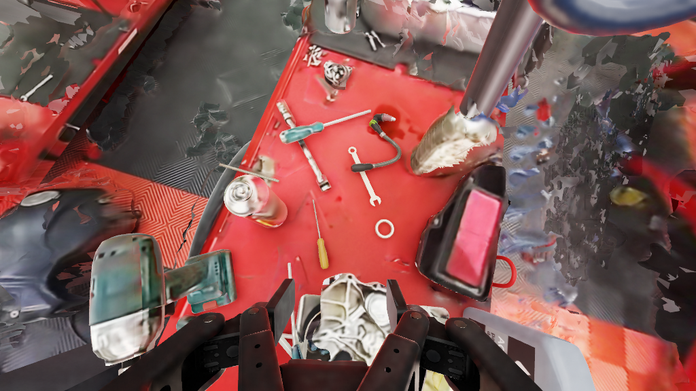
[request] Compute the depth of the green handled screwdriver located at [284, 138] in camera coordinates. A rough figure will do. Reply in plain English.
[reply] I'd estimate 46cm.
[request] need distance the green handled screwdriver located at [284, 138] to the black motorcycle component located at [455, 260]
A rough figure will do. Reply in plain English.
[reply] Best guess: 43cm.
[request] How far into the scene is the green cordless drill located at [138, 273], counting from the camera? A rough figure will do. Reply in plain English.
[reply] 23cm, roughly.
